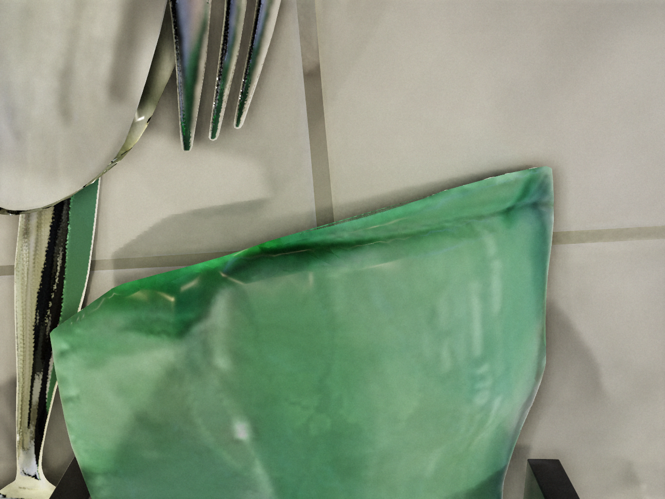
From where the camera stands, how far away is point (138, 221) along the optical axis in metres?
0.14

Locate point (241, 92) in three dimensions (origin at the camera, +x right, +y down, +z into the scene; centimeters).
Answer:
(-1.4, -2.4, 12.1)

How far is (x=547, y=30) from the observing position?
0.408ft

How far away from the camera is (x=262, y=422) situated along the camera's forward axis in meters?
0.13

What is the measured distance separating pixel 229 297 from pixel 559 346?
0.07 meters

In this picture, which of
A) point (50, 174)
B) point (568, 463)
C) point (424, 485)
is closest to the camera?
point (50, 174)

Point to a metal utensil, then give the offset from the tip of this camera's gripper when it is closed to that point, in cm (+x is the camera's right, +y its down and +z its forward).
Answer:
[185, 46], offset (-1.6, -7.4, -7.5)

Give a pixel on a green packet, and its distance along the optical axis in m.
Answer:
(444, 332), 0.130 m

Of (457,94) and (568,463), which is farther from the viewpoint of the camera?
(568,463)

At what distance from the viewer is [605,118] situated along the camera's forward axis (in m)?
0.13

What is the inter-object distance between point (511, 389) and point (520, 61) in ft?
0.19

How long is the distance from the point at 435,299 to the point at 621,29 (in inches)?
2.02

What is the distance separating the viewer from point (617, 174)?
0.14 m

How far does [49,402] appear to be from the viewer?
15.4 cm

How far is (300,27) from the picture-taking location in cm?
12.5

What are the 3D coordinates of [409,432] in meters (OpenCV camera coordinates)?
(0.013, 0.032, 0.138)

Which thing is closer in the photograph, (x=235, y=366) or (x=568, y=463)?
(x=235, y=366)

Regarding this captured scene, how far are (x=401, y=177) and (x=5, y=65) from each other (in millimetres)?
65

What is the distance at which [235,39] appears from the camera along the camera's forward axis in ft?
0.36
